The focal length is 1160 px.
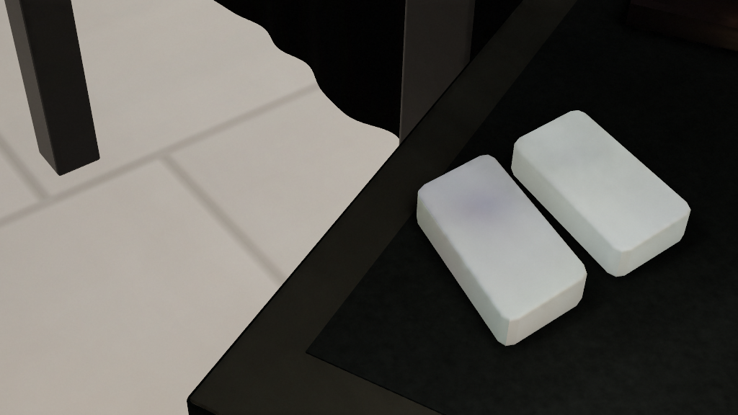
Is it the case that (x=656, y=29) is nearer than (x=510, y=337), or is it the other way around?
(x=510, y=337)

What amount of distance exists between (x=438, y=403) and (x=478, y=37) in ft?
0.84

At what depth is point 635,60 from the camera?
0.43 metres

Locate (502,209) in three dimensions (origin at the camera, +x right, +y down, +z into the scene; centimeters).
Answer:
(4.0, 0.1, 35.0)

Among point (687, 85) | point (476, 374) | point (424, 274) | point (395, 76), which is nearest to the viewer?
point (476, 374)

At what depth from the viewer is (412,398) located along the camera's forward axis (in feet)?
1.02

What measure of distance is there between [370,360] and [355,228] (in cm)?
5.3

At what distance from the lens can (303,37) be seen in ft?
3.09

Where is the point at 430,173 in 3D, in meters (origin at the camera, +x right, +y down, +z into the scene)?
(0.020, -0.011, 0.380)

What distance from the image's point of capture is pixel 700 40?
43.3 centimetres

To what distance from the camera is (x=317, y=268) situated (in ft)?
1.14

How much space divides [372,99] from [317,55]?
67mm

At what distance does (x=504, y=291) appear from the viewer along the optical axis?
325 mm

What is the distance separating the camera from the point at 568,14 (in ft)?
1.47

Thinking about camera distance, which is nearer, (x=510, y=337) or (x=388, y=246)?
(x=510, y=337)

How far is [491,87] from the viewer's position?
0.41 m

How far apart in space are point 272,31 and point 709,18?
0.58m

